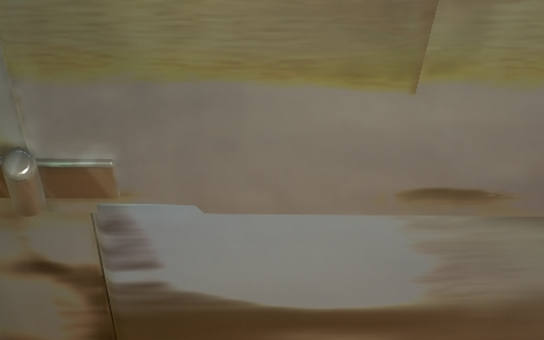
Point (374, 221) nearer to the lens than point (282, 34)? True or false?
=> False.
Point (497, 30) nearer to the lens than point (83, 218)? True or false?
=> True.
Is point (382, 105) less than 1500mm from the camera? True or false?
=> True.
So how far away from us is point (334, 137) in this picture (mm)? Tell me briefly.
=> Somewhere near 775mm.
Could you estimate how far point (443, 178) is from the camera (mm)? Tell me briefly.
=> 819mm.
